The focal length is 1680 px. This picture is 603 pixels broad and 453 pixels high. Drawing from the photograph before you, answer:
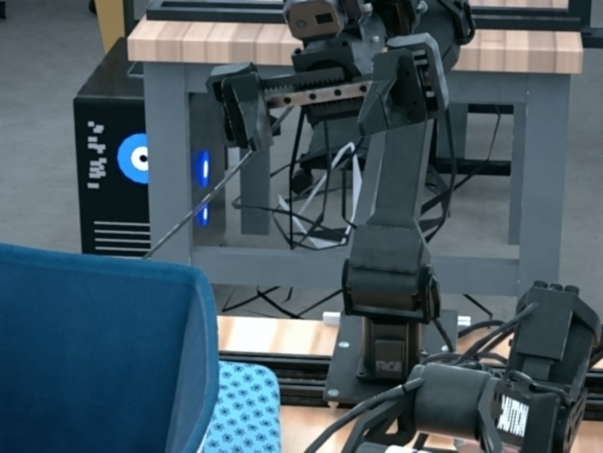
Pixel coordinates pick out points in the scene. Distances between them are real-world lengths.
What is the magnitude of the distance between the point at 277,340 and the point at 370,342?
0.179 metres

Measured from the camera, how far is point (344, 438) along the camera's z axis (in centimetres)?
160.1

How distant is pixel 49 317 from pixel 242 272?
1.694 meters

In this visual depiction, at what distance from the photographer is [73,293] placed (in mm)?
1355

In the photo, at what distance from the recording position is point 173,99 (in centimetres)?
293.4

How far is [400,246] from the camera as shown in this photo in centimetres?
158.5

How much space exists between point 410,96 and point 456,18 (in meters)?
0.394

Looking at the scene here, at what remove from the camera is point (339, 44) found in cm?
128.4

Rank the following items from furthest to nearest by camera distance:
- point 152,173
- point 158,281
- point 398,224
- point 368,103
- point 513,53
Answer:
point 152,173 > point 513,53 > point 398,224 > point 158,281 > point 368,103

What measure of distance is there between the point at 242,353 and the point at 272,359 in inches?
1.33

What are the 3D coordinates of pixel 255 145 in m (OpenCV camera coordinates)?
(-0.033, -0.058, 1.220)

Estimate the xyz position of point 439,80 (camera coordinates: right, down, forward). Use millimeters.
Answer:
(102, -108, 1250)

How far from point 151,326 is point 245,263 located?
169.0cm

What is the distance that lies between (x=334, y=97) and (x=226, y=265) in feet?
5.872

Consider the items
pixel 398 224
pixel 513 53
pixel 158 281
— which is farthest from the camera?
pixel 513 53

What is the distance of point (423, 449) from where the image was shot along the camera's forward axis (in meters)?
1.296

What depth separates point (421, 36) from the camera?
1.250 meters

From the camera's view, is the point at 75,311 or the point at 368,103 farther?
the point at 75,311

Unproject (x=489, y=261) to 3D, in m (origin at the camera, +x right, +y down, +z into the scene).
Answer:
(0.336, 0.062, 3.007)

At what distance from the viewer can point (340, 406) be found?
165.2 centimetres

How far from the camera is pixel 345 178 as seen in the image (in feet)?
9.410

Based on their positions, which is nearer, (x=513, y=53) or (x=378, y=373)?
(x=378, y=373)

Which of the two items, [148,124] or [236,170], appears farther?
[148,124]
